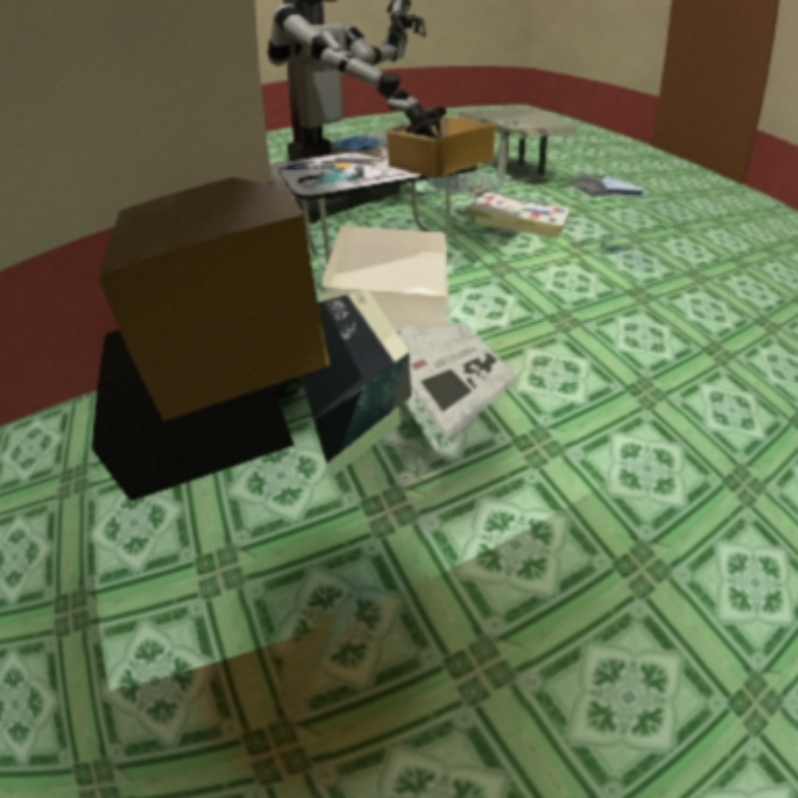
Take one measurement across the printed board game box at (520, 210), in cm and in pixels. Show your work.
Actual size ≈ 37.9 cm
Edge pixels: (473, 202), (568, 220)
Apparent size = sqrt((568 - 473)^2 + (220 - 202)^2) = 97 px
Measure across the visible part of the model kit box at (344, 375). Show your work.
Actual size ≈ 20.6 cm
Edge pixels: (304, 387), (408, 357)
Apparent size = sqrt((408 - 304)^2 + (387 - 357)^2) = 108 px
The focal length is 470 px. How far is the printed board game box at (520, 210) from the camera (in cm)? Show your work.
Depth = focal length * actual size / apparent size = 470 * 37.9 / 97 = 183.6 cm
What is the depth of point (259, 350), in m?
0.750
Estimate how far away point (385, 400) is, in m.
0.891
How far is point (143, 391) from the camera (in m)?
0.769
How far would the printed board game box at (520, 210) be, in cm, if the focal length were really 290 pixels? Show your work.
Depth = focal length * actual size / apparent size = 290 * 37.9 / 97 = 113.3 cm
